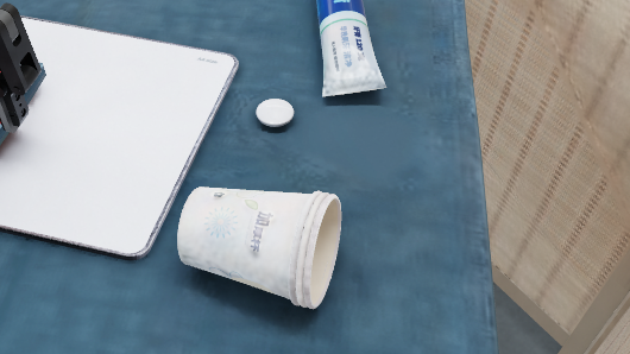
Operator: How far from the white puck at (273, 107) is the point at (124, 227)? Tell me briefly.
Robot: Around 15.4 centimetres, point to point.
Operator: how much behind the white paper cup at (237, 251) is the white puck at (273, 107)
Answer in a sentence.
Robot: The white puck at (273, 107) is 13.7 centimetres farther back.
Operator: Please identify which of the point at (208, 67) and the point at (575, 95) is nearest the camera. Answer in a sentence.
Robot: The point at (208, 67) is closer.
